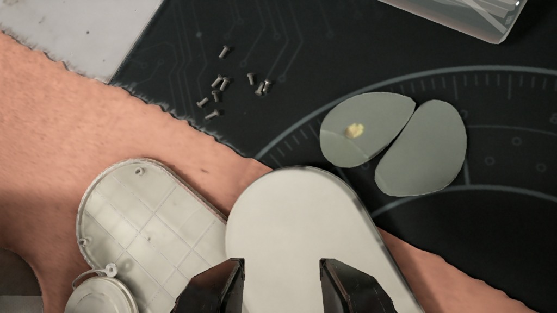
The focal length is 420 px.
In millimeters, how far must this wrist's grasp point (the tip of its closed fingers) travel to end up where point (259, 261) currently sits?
67

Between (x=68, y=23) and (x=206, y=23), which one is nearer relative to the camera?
(x=206, y=23)

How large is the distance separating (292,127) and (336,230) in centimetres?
5.3

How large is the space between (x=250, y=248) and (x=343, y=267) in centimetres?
8.2

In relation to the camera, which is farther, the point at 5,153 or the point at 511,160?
the point at 5,153

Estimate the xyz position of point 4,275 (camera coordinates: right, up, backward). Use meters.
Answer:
(-0.115, -0.050, -0.178)

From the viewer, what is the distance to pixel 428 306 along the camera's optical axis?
0.520ft

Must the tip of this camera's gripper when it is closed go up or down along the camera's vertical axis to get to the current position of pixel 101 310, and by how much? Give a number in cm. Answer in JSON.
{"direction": "down", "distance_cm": 3.7}

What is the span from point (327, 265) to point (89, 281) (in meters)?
0.13

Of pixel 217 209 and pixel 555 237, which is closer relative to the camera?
pixel 555 237

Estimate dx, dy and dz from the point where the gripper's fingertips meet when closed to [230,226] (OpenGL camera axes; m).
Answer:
(-0.020, -0.002, -0.071)

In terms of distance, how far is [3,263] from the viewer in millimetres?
183

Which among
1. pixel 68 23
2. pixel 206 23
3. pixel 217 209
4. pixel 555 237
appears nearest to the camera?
pixel 555 237

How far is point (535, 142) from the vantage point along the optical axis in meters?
0.17

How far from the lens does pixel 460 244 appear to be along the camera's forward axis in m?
0.16

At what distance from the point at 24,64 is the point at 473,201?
0.24 meters

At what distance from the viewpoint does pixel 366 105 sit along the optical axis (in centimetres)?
18.3

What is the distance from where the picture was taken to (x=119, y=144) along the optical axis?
20.7 cm

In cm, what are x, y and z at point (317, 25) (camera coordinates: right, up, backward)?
(1.9, 6.3, -20.3)

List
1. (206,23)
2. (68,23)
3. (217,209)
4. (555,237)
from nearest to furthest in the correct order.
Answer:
(555,237) → (217,209) → (206,23) → (68,23)

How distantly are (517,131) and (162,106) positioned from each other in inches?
6.27

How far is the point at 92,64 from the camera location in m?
0.23

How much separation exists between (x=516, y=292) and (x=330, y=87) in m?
0.11

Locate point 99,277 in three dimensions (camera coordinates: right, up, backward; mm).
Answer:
(-77, -53, -182)

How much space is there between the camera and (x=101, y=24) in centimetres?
23.3

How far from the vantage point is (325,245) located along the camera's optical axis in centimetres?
16.3

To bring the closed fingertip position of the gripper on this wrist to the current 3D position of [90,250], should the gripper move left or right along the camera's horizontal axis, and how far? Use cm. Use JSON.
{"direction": "left", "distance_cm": 8.6}
